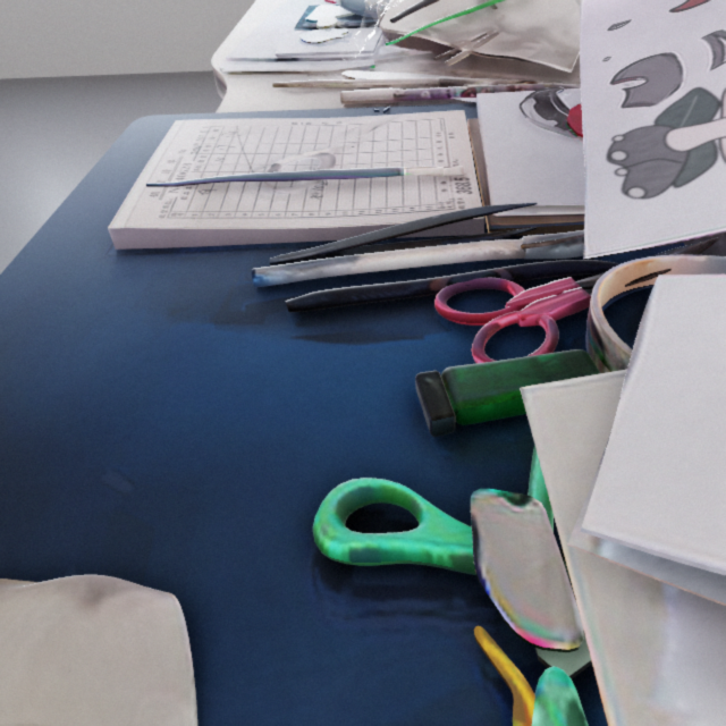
How far does the small pink scissors at (532, 300) lie from the point of view of this shot, in cm?
Answer:
About 25.7 centimetres
Find the depth of the black pen at (520, 271). Report lengths in cm.
Answer:
About 27.1 centimetres
Relative to the green scissors at (454, 539), how far back does the white pen at (309, 270) sit, in cm?
Answer:
About 10.1 centimetres
Pixel (458, 401) and pixel (630, 431): which is further from the camera?
Answer:
Pixel (458, 401)
distance camera pixel (467, 94)
Report lengths in cm.
Answer:
About 42.2 centimetres
Quick one: pixel (685, 200) or pixel (437, 125), which is farther out from the camera?
Answer:
Pixel (437, 125)
how far away is pixel (550, 725) from the camera in this shot
Report lengths in cm.
Answer:
About 14.5 centimetres
Quick one: depth of pixel (437, 92), in cm?
Answer:
About 42.4 centimetres
